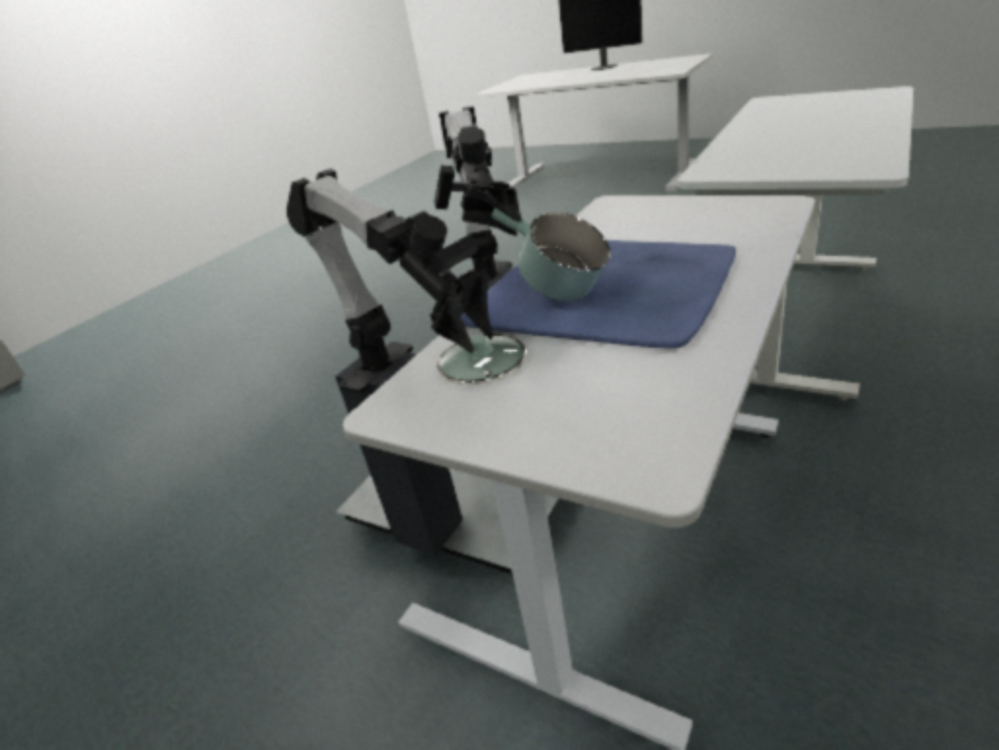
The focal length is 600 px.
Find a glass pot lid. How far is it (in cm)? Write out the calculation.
Position in the image: (449, 364)
Opposite edges: (437, 359), (524, 359)
Span in the image = 524 - 437 = 87 px
Real span ~ 16.9 cm
Depth = focal length * real span / span in the image = 600 * 16.9 / 87 = 116.6 cm
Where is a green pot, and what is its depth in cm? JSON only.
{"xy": [570, 250], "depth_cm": 131.2}
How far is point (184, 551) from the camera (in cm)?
191.2
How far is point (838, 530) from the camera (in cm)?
158.4
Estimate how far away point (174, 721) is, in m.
1.430
